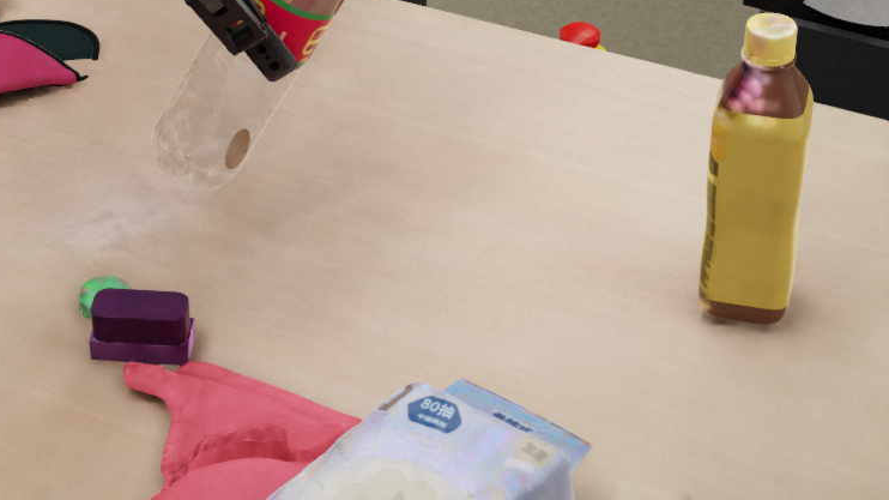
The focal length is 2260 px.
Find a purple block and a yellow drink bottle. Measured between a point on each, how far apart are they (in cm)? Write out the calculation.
Purple block: pixel (158, 333), depth ≈ 142.4 cm
Yellow drink bottle: pixel (753, 98), depth ≈ 136.2 cm
Offset across the image ≈ 39.1 cm
Depth offset = 142.4 - 136.2 = 6.2 cm
Straight-line distance = √(offset across the image² + depth offset²) = √(39.1² + 6.2²) = 39.6 cm
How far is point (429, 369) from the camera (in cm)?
142.5
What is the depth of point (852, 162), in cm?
159.5
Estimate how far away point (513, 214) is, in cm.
155.8
